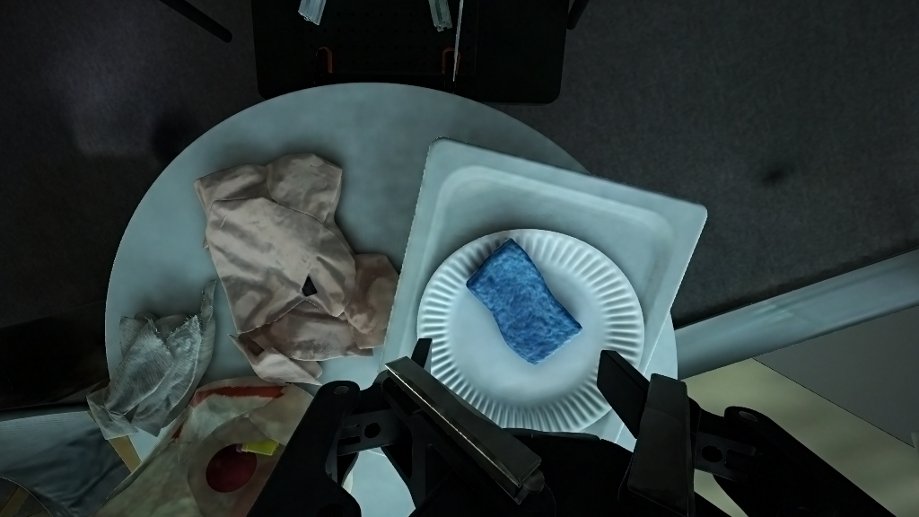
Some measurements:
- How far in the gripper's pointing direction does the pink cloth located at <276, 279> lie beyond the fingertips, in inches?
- approximately 10.7 inches
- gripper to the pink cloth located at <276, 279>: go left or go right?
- left
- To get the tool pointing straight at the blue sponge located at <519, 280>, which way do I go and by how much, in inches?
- right by 0.9 inches, then up by 0.6 inches
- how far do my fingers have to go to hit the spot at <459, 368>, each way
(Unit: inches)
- left by 1.3 inches, then down by 3.4 inches, then forward by 5.1 inches
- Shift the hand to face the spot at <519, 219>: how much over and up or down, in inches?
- right by 1.0 inches, then up by 2.8 inches
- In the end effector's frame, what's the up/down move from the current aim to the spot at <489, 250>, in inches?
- up by 1.6 inches
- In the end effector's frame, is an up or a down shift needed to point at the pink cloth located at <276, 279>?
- down
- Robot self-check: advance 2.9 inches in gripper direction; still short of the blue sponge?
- yes
